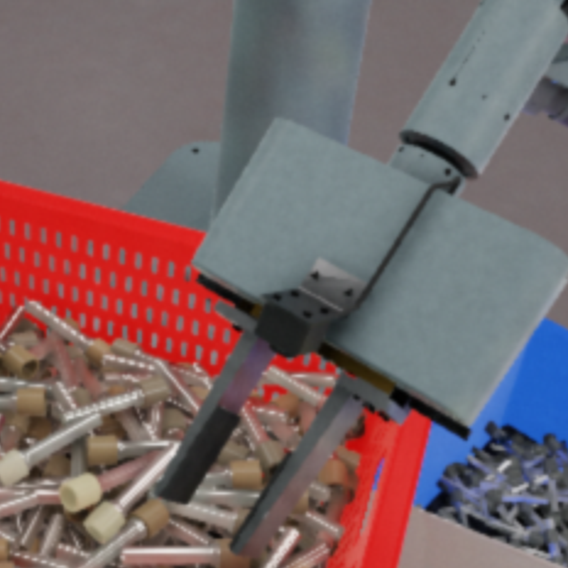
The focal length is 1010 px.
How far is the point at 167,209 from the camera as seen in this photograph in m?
1.588

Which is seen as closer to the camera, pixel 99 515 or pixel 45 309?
pixel 99 515

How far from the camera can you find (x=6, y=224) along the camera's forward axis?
2.725 feet

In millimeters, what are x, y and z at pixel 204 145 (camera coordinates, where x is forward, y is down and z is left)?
(1721, -234, 136)

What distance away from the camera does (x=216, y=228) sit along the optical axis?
0.492m

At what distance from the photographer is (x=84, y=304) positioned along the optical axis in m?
0.857

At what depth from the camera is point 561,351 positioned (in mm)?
1621

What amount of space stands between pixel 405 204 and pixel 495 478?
1.213m

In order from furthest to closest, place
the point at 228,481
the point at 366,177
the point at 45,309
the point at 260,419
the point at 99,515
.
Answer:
the point at 45,309 > the point at 260,419 > the point at 228,481 > the point at 99,515 > the point at 366,177

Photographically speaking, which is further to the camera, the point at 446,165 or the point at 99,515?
the point at 99,515

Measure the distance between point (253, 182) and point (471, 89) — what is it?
0.107 m

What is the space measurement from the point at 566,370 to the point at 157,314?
3.162 feet

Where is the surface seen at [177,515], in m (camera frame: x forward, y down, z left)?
(0.718, 0.167, 0.077)

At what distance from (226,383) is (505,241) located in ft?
0.456

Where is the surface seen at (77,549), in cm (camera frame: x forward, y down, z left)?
(67.6, 18.4, 14.2)

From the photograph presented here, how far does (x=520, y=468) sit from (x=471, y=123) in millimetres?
1236

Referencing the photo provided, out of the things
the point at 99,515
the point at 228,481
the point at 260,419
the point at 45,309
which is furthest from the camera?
the point at 45,309

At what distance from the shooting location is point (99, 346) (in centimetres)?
83.6

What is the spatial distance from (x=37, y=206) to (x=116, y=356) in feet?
0.455

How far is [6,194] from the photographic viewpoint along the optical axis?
818 millimetres

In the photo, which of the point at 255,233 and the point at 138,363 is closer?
the point at 255,233

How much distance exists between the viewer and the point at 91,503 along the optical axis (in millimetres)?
675

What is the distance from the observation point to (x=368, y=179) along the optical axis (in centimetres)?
47.2
